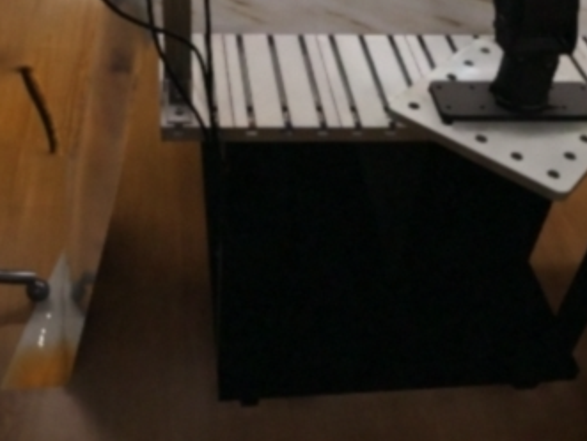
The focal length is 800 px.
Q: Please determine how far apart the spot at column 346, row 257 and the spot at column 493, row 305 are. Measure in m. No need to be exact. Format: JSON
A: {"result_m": 0.3}
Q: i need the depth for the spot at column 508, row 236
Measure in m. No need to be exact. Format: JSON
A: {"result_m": 1.5}
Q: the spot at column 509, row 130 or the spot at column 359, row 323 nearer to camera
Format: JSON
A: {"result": "spot at column 509, row 130"}
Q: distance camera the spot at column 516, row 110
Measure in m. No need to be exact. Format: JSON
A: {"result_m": 0.9}
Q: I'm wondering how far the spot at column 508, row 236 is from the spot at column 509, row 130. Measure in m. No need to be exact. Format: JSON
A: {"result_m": 0.7}
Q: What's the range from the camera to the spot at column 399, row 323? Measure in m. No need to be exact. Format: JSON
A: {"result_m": 1.5}
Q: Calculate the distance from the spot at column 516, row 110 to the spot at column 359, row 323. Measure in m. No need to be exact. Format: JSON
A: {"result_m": 0.7}
